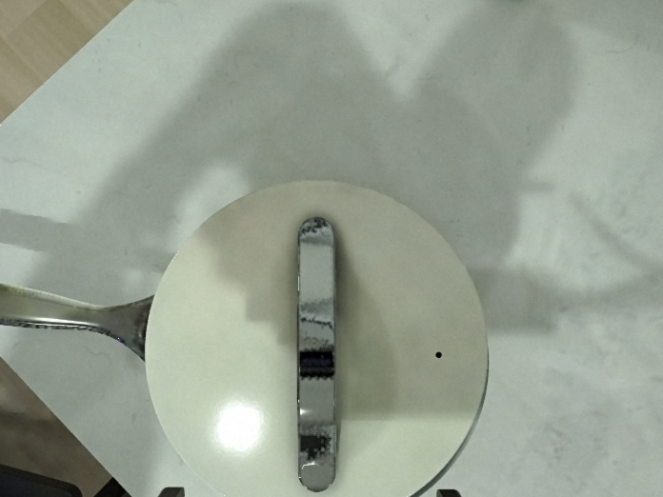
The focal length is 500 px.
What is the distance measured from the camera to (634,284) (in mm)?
424

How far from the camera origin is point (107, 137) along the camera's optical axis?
16.55 inches

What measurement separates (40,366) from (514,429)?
39.7 centimetres

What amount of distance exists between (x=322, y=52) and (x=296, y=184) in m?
0.173

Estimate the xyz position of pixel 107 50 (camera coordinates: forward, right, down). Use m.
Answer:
(0.424, -0.190, -0.167)

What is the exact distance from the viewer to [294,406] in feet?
0.996

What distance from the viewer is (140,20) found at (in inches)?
16.76

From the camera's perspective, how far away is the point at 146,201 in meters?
0.419

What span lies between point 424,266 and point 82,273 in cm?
28.5

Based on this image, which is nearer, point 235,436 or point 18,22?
point 235,436

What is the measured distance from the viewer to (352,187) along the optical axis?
12.27 inches

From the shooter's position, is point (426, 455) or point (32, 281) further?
point (32, 281)

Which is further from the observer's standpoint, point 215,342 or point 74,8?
point 74,8

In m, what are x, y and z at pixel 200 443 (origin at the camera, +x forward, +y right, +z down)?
(0.302, -0.080, 0.119)

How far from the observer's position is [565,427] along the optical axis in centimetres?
41.7

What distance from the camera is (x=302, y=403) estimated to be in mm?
276

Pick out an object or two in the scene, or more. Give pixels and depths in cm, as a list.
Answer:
- pot lid (261, 292): 30.6 cm
- white pot (15, 305): 30.1 cm

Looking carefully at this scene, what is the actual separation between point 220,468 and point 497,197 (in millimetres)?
299
